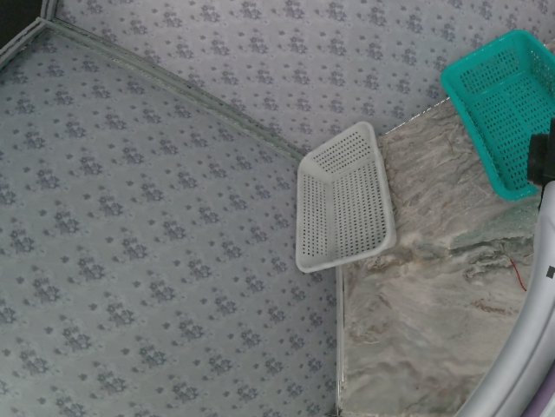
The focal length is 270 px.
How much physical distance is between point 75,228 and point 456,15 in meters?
0.84

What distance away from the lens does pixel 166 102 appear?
0.56 meters

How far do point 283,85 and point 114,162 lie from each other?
42.0 centimetres

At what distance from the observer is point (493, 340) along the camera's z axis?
319 millimetres

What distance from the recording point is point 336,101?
25.06 inches

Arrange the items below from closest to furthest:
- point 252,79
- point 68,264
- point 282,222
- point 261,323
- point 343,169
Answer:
1. point 68,264
2. point 261,323
3. point 252,79
4. point 282,222
5. point 343,169

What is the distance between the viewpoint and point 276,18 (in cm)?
45.4

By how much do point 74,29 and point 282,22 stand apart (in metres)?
0.49

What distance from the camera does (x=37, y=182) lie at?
1.054 feet

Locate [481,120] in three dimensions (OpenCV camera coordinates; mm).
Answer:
(467, -201, 465)

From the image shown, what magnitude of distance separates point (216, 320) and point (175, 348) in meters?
0.10

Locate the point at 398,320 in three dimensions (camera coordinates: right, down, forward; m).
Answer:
(0.254, 0.234, 0.490)

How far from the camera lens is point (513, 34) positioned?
330 millimetres

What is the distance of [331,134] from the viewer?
0.74 metres

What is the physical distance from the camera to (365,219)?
657 millimetres

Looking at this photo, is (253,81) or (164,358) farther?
(253,81)

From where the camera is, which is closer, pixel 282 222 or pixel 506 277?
pixel 506 277
